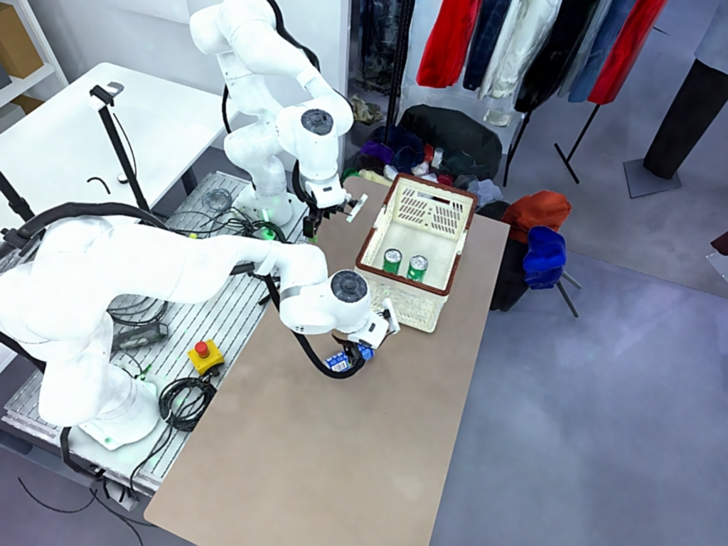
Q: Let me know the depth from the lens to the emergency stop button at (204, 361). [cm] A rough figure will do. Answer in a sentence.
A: The range from the camera to the emergency stop button at (204, 361) is 128 cm.
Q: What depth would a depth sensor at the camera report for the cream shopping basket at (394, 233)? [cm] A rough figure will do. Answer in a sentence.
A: The camera's distance to the cream shopping basket at (394, 233) comes out to 150 cm.
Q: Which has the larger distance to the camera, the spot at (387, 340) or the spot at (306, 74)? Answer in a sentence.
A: Of the spot at (387, 340) and the spot at (306, 74), the more remote from the camera is the spot at (387, 340).
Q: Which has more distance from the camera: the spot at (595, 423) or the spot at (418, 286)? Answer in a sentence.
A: Comparing the spot at (418, 286) with the spot at (595, 423), the object at greater depth is the spot at (595, 423).
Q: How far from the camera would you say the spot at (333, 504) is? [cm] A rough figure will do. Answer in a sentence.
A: The distance between the lens and the spot at (333, 504) is 103 cm.
